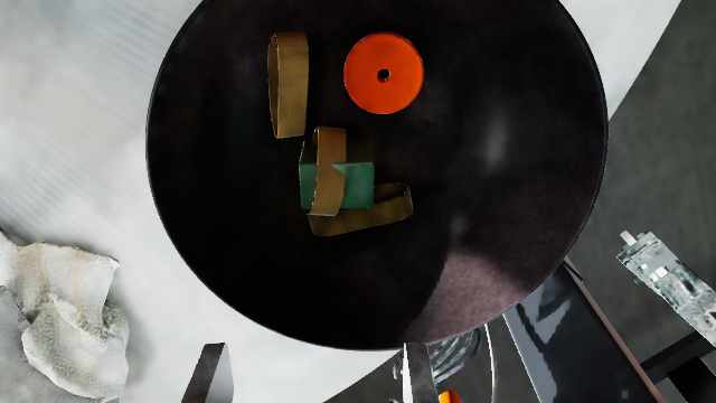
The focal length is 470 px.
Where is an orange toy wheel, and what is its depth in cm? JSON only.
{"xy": [393, 99], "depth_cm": 21.9}
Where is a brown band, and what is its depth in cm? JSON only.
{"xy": [322, 203], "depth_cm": 21.3}
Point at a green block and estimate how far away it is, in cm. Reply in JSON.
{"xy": [357, 161], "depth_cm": 21.1}
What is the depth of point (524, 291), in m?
0.205
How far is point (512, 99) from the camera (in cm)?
21.4
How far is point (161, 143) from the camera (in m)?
0.176
